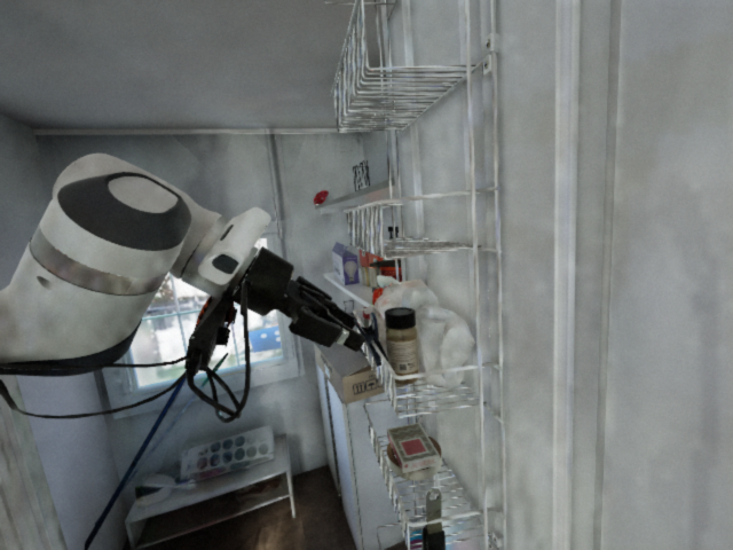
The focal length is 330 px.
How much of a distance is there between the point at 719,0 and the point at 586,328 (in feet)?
0.659

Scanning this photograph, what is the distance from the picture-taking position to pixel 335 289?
1889 millimetres

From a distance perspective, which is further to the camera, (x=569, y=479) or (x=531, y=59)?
(x=569, y=479)

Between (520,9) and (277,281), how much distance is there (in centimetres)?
34.2

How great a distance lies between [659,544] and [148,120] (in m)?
1.832

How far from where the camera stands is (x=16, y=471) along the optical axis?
567 mm

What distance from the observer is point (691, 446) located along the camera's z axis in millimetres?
191

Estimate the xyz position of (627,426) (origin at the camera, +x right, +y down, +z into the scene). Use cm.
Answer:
(18.2, 10.6, 23.0)

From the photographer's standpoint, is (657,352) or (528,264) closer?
(657,352)

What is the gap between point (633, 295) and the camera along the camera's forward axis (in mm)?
213

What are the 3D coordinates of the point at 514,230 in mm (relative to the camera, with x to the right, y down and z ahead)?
(143, -43, 318)

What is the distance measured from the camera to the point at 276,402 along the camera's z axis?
186.7 cm

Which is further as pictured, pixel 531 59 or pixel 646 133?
pixel 531 59

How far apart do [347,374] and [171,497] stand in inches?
43.46

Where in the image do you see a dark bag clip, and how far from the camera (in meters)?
(370, 334), 0.473 meters

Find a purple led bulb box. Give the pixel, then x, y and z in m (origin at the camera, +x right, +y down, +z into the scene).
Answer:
[347,270], at (-0.085, -0.018, 1.474)

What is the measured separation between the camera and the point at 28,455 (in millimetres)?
583

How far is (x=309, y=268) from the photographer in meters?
1.826

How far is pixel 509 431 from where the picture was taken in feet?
1.224
